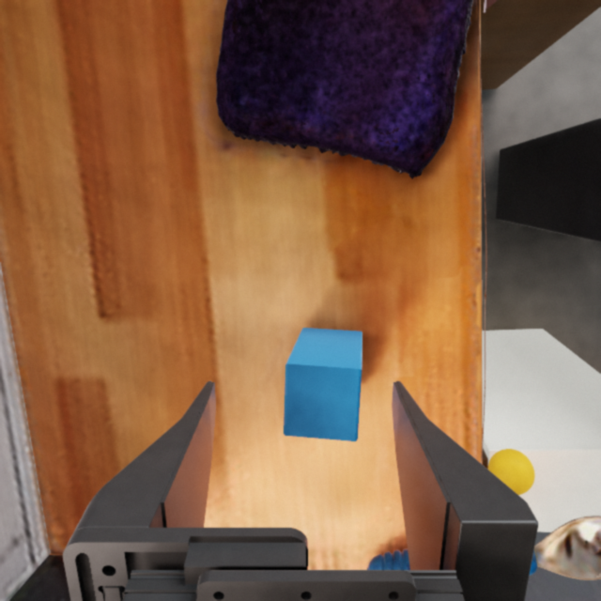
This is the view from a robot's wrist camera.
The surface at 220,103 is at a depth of 24.4 cm.
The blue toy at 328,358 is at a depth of 22.4 cm.
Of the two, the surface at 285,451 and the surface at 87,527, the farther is the surface at 285,451.
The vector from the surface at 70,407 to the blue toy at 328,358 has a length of 15.9 cm.
